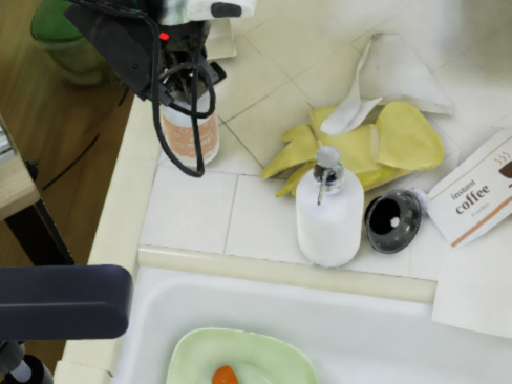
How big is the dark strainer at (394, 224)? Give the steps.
Real span ≈ 7.1 cm
Edge pixels: (386, 193), (401, 250)
Apparent span = sqrt((401 - 386)^2 + (250 - 193)^2) = 59 px
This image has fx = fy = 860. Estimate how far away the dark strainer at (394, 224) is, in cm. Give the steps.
Depth = focal length * real span / apparent span = 860 * 7.1 / 59 = 103.5 cm
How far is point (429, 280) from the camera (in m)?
1.000
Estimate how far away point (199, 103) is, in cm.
102.3
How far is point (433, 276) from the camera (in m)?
1.000
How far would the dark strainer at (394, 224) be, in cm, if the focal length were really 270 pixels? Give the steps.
Depth = focal length * real span / apparent span = 270 * 7.1 / 59 = 32.5 cm
